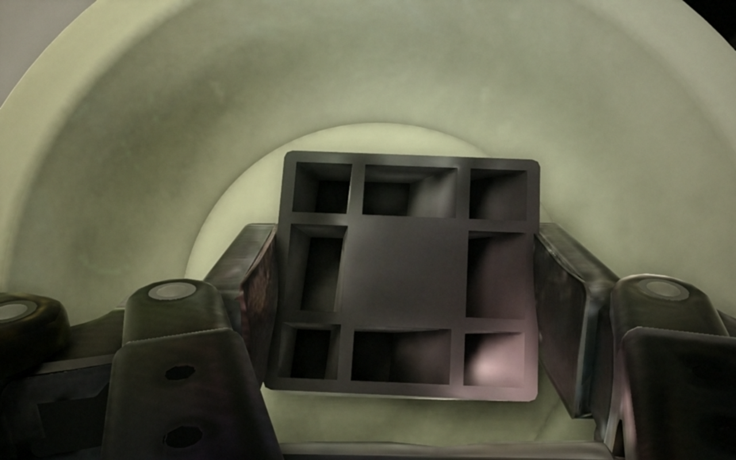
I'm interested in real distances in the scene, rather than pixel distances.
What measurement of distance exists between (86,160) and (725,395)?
11.1cm

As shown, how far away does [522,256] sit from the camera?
0.111 meters

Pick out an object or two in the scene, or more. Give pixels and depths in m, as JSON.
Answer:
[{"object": "dark square block", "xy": [421, 260], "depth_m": 0.110}]

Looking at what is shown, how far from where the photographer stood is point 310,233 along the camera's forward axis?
0.124 meters

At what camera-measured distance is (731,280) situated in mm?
106

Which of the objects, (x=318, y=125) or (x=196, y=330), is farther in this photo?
(x=318, y=125)

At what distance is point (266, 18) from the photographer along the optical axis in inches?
5.00

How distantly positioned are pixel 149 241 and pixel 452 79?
0.255 feet

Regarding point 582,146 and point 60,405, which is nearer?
point 60,405

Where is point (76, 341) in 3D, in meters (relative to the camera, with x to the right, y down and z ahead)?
(-0.037, 0.014, 0.076)

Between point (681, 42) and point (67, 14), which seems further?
point (67, 14)

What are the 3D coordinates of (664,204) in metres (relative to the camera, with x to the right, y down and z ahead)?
(0.058, -0.005, 0.118)

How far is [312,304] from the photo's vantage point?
0.413 feet

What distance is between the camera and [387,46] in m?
0.136

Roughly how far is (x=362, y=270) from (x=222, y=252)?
0.044m

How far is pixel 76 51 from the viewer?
114 millimetres

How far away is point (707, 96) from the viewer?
4.29 inches

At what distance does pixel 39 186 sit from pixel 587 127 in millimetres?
109
